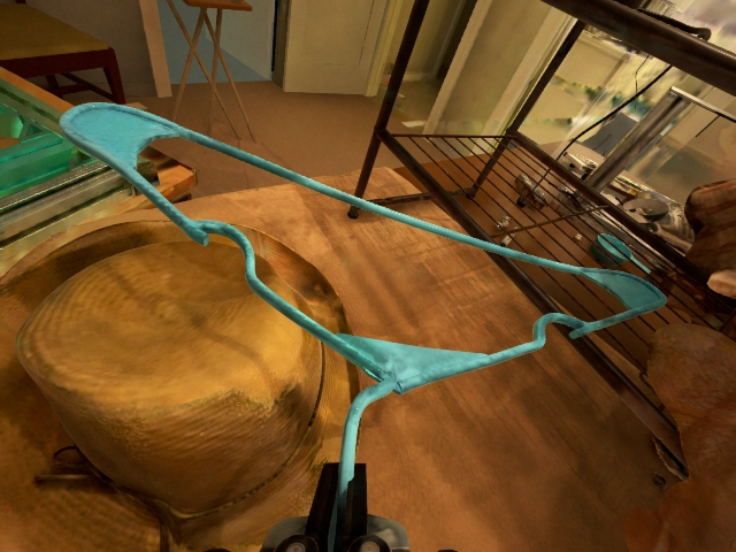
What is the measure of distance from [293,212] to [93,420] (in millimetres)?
353

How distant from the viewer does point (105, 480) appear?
19.6 cm

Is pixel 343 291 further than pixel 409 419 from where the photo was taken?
Yes

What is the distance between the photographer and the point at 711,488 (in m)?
0.190

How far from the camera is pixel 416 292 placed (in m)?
0.432

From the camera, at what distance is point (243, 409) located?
179 mm

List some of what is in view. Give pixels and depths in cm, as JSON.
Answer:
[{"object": "blue hanger", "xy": [383, 361], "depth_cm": 15.4}, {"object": "dark metal rack", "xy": [712, 59], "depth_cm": 16.5}]

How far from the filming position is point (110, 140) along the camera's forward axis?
0.574ft

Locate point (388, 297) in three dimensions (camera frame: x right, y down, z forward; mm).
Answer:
(26, 28, 413)

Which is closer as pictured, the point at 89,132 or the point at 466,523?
the point at 89,132

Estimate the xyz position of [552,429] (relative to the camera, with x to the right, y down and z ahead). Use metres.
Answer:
(0.208, 0.173, 0.355)

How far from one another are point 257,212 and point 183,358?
11.93 inches

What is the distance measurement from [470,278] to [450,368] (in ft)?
1.136

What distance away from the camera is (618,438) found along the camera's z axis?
37.5 cm

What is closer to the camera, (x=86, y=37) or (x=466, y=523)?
(x=466, y=523)

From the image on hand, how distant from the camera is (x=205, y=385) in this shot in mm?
165

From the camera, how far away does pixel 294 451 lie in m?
0.221

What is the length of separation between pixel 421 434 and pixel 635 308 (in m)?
0.211
